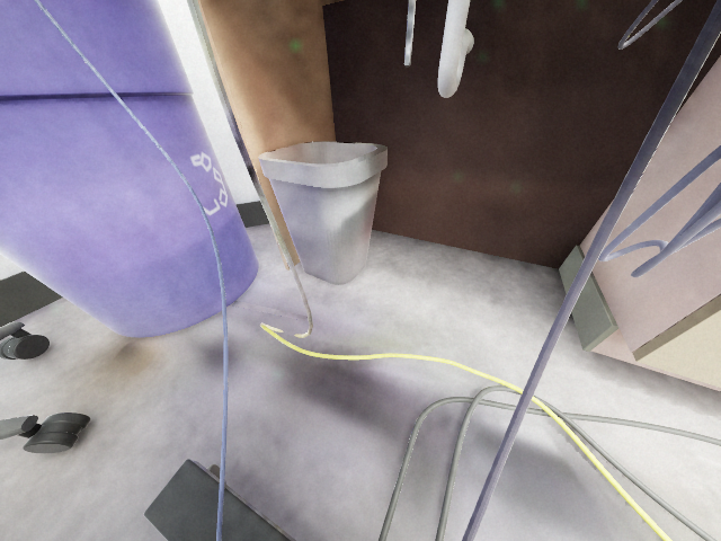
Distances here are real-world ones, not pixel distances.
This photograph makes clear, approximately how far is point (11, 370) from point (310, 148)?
0.97 m

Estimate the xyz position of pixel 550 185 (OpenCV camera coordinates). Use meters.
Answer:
(0.552, -0.247, 0.614)

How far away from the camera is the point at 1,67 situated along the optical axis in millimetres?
271

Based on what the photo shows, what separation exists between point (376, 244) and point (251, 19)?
2.268 ft

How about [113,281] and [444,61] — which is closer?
[444,61]

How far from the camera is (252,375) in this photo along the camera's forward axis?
49.5 centimetres

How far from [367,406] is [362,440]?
0.06 meters

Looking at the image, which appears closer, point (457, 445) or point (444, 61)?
point (457, 445)

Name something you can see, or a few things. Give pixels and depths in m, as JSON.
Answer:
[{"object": "waste bin", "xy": [343, 175], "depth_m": 0.441}]

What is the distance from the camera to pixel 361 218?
22.89 inches

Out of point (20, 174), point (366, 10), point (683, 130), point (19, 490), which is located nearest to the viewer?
point (20, 174)

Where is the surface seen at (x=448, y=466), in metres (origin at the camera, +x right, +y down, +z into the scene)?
(0.152, 0.336, 0.363)

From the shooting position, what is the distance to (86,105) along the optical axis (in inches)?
13.03

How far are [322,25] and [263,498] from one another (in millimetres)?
1138

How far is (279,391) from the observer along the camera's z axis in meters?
0.47

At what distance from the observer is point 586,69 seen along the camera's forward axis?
471mm

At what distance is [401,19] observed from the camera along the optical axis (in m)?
0.56

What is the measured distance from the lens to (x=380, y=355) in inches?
20.11
